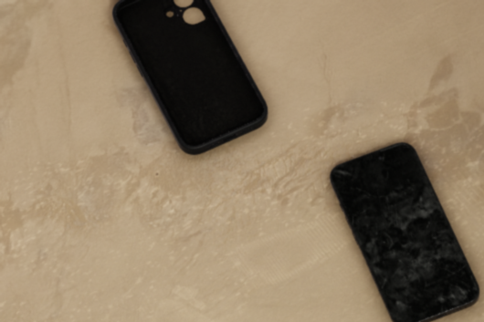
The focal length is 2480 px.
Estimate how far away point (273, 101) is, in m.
1.961
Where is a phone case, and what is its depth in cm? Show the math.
Location: (198, 108)
Edges: (147, 86), (232, 41)
Size in pixels = sqrt((232 - 147)**2 + (86 - 41)**2) = 96 px
Physical size ~ 7.8 cm
Distance = focal length * physical size / size in pixels = 2480 * 7.8 / 96 = 201.5 cm
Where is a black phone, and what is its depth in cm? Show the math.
Location: (395, 216)
Edges: (362, 254), (446, 216)
Size in pixels = sqrt((446 - 362)**2 + (254 - 216)**2) = 92 px
Physical size ~ 7.1 cm
Distance = focal length * physical size / size in pixels = 2480 * 7.1 / 92 = 191.4 cm
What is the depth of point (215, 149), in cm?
194.1
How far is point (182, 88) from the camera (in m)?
1.963
